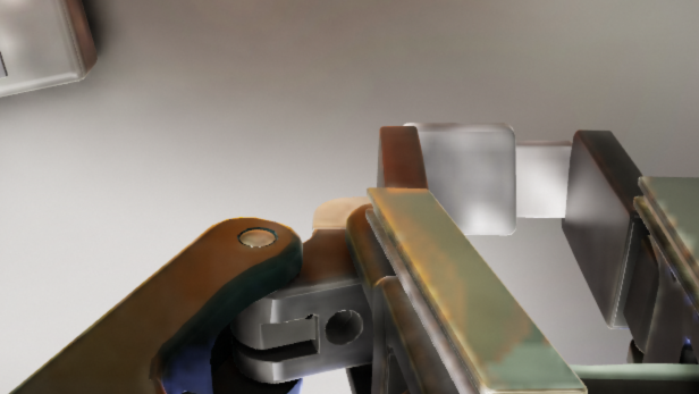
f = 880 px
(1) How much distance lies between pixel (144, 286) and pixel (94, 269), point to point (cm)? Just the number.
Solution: 18.7
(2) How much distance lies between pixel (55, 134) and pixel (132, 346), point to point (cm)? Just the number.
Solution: 18.8
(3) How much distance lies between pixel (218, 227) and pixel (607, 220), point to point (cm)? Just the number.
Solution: 6.6
